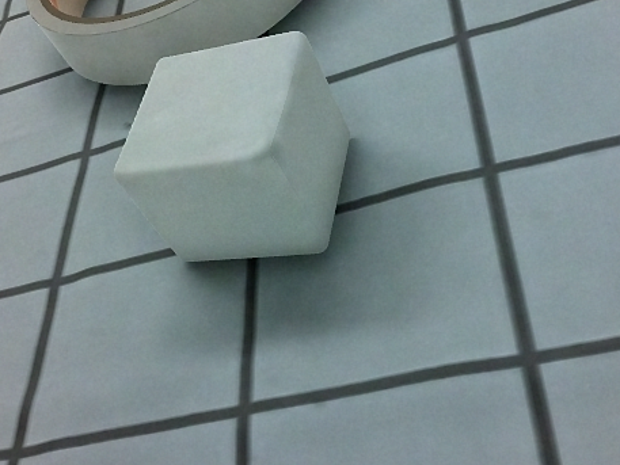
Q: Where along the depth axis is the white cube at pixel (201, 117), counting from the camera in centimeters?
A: approx. 14.2 cm
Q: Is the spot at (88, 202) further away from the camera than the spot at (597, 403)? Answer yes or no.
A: yes
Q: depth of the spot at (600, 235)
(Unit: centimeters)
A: approx. 13.2 cm
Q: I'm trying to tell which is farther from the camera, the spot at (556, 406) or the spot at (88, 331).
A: the spot at (88, 331)
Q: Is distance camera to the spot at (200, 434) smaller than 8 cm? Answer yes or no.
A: no
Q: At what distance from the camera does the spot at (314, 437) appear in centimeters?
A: approx. 12.9 cm
